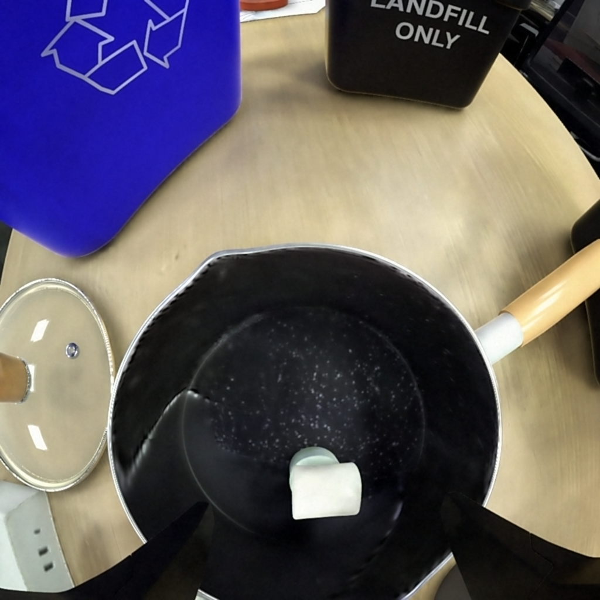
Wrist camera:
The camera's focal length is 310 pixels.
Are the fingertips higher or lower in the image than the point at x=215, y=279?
Lower
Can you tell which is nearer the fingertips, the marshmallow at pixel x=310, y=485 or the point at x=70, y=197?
The marshmallow at pixel x=310, y=485
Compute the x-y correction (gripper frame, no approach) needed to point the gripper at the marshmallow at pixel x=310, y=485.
6 millimeters left, then 14 millimeters down
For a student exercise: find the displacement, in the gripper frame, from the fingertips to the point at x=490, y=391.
71 millimeters right, then 29 millimeters up, then 31 millimeters forward
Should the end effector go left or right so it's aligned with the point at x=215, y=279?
Left
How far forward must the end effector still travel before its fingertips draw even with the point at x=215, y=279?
Around 58 millimeters
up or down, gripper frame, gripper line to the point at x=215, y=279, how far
74 millimeters up
